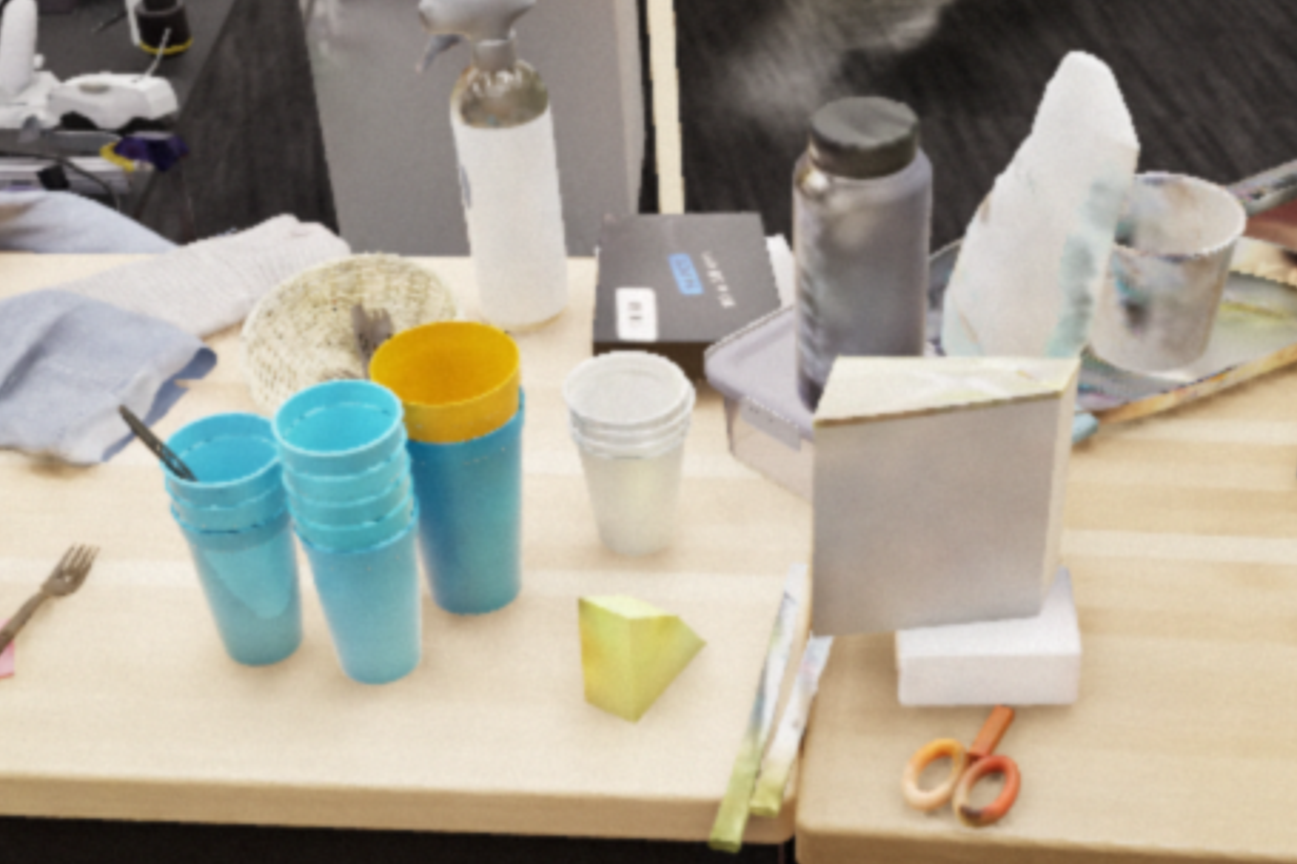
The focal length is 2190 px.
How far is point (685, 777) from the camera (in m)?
1.29
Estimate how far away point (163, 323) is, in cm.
166.3
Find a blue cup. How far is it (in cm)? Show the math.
Location: (323, 437)
Endpoints: (271, 427), (401, 427)
Apparent size = 401 - 271 = 130 px
Actual size ≈ 7.8 cm
Distance from the camera = focal length · actual size / apparent size = 2190 · 7.8 / 130 = 131.4 cm
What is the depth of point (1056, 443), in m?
1.23
